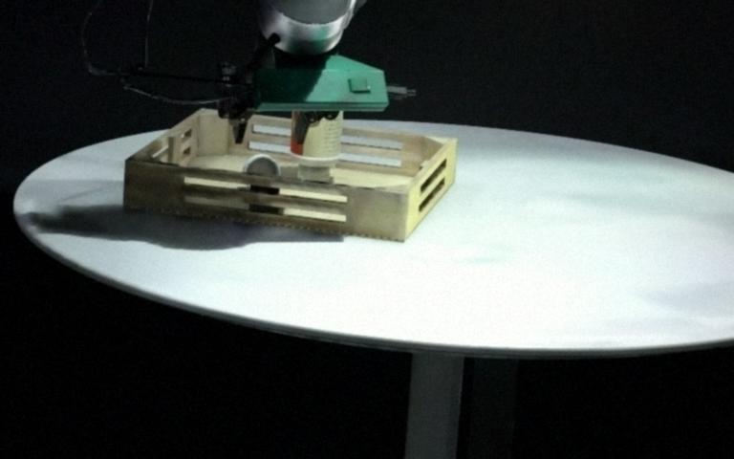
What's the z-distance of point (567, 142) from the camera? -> 2.96 m
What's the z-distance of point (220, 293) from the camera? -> 2.25 m
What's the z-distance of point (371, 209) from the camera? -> 2.46 m
